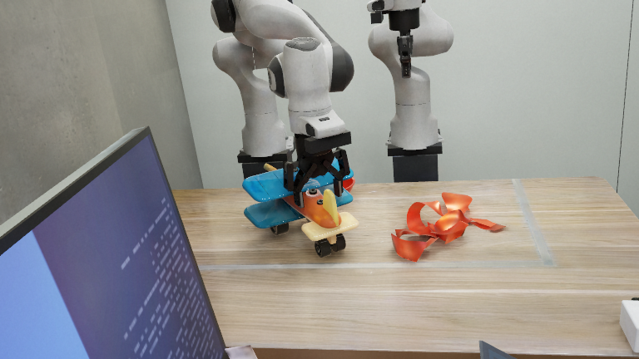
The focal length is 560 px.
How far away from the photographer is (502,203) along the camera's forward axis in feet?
4.40

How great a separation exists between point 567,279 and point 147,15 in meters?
1.82

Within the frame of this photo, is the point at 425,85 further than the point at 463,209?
Yes

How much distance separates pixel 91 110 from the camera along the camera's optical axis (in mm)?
1786

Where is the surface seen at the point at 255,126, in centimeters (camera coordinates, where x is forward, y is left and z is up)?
(181.7, 21.1, 17.3)

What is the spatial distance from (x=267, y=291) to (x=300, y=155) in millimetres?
277

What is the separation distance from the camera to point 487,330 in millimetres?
884

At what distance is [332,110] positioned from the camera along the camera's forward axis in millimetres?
1104

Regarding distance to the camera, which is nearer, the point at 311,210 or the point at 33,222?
the point at 33,222

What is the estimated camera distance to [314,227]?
3.717ft

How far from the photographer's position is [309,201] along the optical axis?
1.17m

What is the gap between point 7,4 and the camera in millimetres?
1448

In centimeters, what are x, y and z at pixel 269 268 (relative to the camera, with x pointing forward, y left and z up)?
(115.1, 10.4, -18.4)

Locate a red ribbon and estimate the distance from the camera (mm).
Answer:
(448, 225), 1215 mm

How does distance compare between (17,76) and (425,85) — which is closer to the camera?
(17,76)

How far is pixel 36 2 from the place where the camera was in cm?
155.7

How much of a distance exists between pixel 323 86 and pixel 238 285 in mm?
423

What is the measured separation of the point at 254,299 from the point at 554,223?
67.1cm
